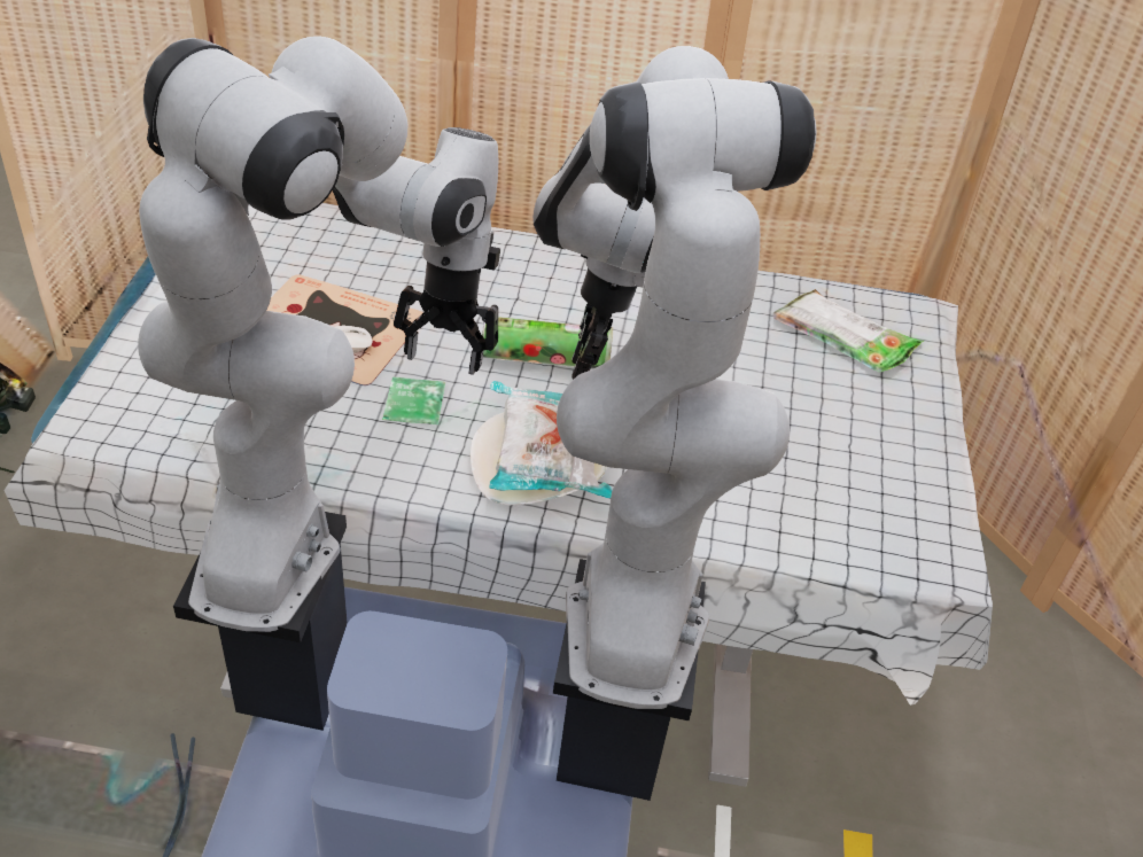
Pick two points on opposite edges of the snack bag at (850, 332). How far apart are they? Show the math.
True size ~ 21.5 cm
Endpoints: (788, 303), (906, 359)
Size in the image = sqrt((906 - 788)**2 + (359 - 303)**2) = 131 px
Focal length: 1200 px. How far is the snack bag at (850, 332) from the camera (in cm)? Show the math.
Distance = focal length * true size / size in the image = 1200 * 21.5 / 131 = 196.9 cm
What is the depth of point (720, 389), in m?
1.305
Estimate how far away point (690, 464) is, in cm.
130.5
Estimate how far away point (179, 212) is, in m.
1.136
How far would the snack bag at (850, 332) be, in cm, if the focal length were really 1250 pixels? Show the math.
Distance = focal length * true size / size in the image = 1250 * 21.5 / 131 = 205.2 cm
